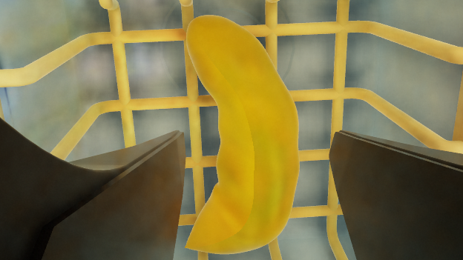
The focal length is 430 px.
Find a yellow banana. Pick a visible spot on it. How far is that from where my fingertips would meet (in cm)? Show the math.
Where the fingertips would meet: pixel (258, 142), depth ≈ 12.8 cm
Yellow banana: pixel (243, 221), depth ≈ 14.1 cm
Ahead = object depth − fingertip depth = 14.1 − 12.8 = 1.3 cm
Right of the fingertips ≈ -0.4 cm
Down from the fingertips ≈ 2.7 cm
Distance = √(ahead² + right² + down²) = √(1.3² + (-0.4)² + 2.7²) = 3.0 cm
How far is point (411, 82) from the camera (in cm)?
13.7
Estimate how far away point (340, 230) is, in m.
0.184
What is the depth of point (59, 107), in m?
0.139
